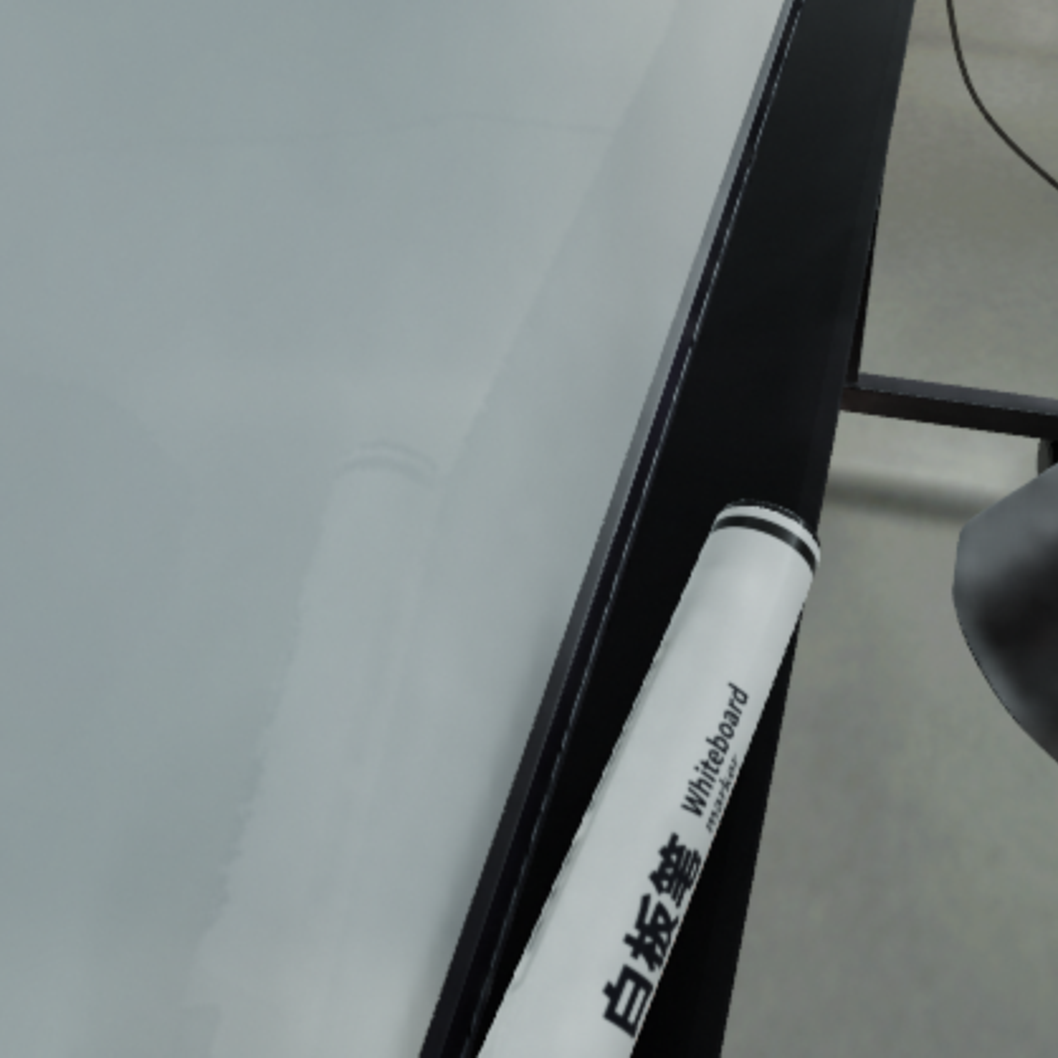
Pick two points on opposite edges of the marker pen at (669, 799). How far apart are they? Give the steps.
True size: about 1.5 cm
Edges: (605, 771), (718, 820)
Apparent size = sqrt((718 - 605)^2 + (820 - 771)^2) = 123 px
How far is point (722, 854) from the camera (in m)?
0.17
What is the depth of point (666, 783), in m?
0.14
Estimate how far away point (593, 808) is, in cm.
14.0
